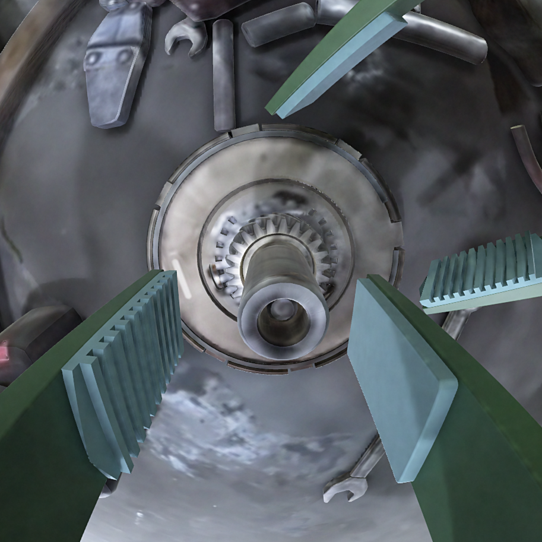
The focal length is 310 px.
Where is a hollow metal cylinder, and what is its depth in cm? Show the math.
Pixel: (295, 335)
Edges: (241, 294), (329, 313)
Apparent size = sqrt((329 - 241)^2 + (313 - 294)^2) = 90 px
True size ≈ 2.4 cm
Depth = focal length * true size / apparent size = 310 * 2.4 / 90 = 8.3 cm
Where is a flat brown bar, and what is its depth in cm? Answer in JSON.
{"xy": [3, 97], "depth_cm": 11.7}
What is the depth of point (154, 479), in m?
0.255
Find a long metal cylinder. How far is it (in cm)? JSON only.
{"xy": [424, 31], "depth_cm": 11.0}
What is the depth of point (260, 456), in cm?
23.7
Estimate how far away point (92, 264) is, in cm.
17.8
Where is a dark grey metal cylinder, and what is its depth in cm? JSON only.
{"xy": [291, 16], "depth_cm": 11.3}
